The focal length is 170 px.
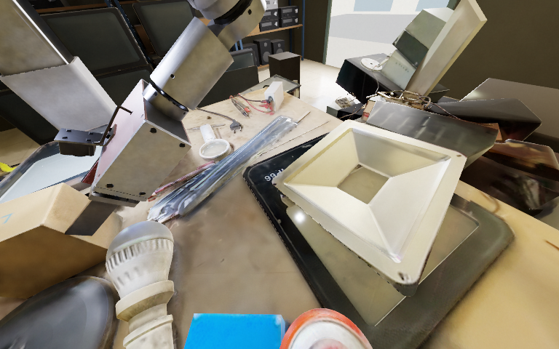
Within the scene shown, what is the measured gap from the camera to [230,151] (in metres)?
0.421

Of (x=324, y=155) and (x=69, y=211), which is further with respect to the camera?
(x=324, y=155)

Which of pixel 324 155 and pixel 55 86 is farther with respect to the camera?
pixel 55 86

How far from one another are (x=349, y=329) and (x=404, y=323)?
0.506ft

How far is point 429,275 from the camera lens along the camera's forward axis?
0.210m

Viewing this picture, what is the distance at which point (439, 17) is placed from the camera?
683mm

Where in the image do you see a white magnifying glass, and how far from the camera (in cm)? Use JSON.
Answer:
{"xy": [209, 152], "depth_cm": 40.2}

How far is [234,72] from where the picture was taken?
67.67 inches

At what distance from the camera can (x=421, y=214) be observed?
9.14 inches

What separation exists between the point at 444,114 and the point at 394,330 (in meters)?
0.863

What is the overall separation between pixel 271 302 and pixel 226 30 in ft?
1.029

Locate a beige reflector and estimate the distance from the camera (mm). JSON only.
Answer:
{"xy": [419, 207], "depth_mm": 244}

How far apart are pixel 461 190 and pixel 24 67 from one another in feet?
3.195

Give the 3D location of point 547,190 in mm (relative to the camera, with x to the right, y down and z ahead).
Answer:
(788, 46, 499)

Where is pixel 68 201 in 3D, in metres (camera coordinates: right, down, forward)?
(-0.278, 0.035, 0.224)

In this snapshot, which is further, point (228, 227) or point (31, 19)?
point (31, 19)

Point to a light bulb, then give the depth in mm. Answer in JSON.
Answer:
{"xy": [137, 246], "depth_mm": 203}

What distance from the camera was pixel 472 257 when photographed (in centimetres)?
21.9

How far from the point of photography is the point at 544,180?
0.515m

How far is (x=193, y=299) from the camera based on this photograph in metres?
0.216
